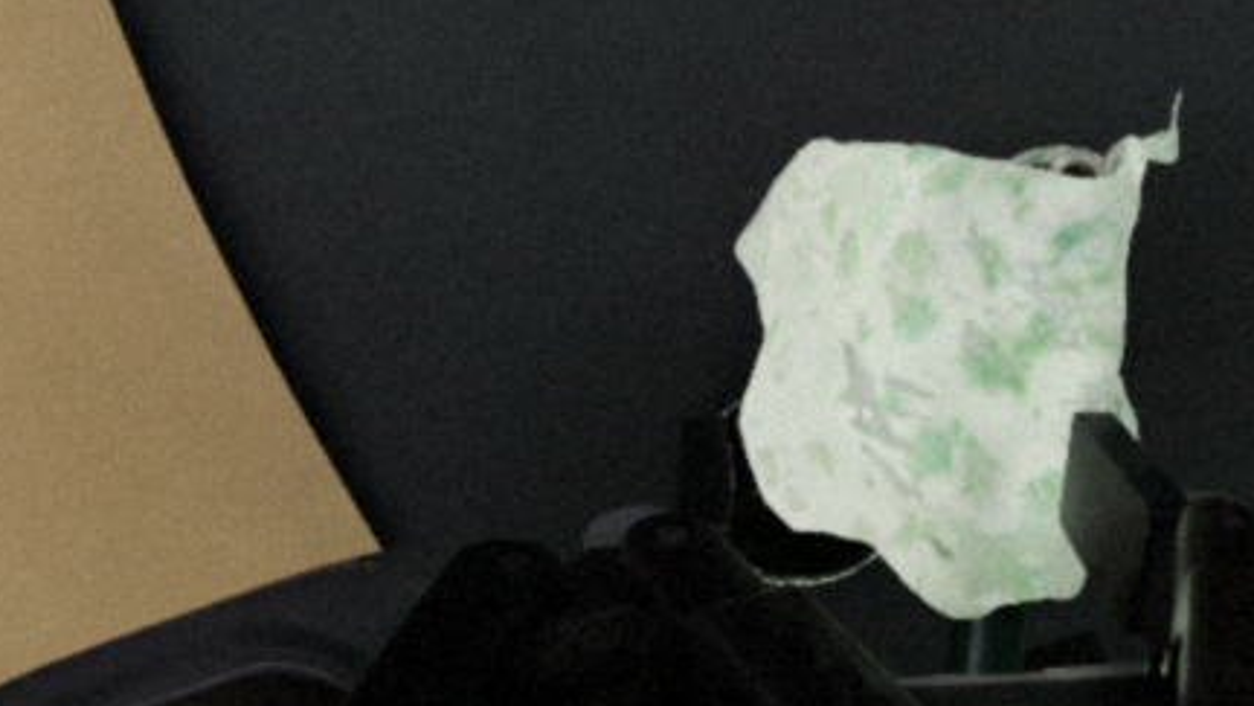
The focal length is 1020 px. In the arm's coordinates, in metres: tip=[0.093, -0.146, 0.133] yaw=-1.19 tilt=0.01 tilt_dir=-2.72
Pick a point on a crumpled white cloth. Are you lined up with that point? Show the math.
Crumpled white cloth: at (956, 475)
Going straight down, the gripper lands at: (832, 299)
Error right in the image ≈ 0.025 m
Error up in the image ≈ -0.031 m
Image right, in the arm's axes = (cos(yaw), sin(yaw)) = (cos(-1.19), sin(-1.19)) = (0.372, -0.928)
Image up, in the arm's axes = (-sin(yaw), cos(yaw)) = (0.928, 0.372)
Move = error right × image right + error up × image up = 0.025 × (0.372, -0.928) + (-0.031) × (0.928, 0.372) = (-0.019, -0.035) m
Target = tip + move = (0.093, -0.146) + (-0.019, -0.035) = (0.074, -0.181) m
Length of the move = √((-0.019)² + (-0.035)²) = 0.040 m
Lined up (within 0.02 m)? 0.040 ≥ 0.02, so no
